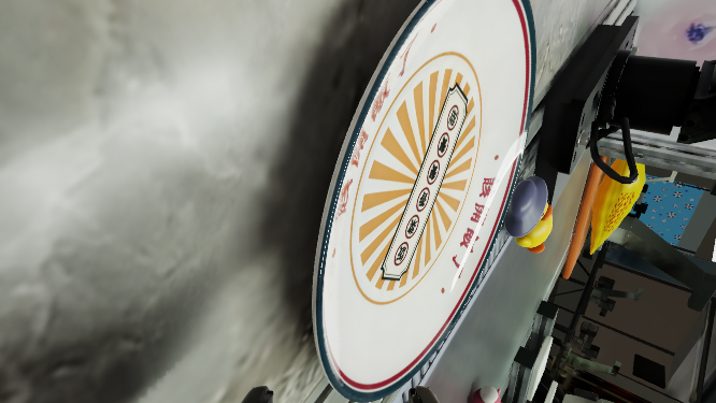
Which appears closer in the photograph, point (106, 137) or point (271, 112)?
point (106, 137)

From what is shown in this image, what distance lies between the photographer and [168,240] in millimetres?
92

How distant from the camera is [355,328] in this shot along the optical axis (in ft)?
0.524

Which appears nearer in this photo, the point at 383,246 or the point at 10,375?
the point at 10,375

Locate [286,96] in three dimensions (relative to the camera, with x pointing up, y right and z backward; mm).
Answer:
(27, -18, -107)

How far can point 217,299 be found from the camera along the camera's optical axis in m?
0.109

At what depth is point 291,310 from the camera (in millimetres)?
138

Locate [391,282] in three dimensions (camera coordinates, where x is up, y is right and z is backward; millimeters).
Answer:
(-35, 15, -182)

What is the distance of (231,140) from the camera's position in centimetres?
9.7

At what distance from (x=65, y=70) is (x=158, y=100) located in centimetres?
1.6

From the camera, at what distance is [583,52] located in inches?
15.27

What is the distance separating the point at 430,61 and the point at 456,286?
5.36 inches

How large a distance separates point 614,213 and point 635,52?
457 millimetres

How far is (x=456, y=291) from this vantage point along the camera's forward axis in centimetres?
23.7

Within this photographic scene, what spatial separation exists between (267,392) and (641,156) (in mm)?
779

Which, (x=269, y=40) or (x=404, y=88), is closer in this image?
(x=269, y=40)

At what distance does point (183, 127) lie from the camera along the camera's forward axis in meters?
0.087

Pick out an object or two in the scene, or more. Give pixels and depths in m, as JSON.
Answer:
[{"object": "white plate", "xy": [370, 278], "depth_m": 0.164}, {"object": "long orange strip", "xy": [584, 215], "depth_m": 0.810}]
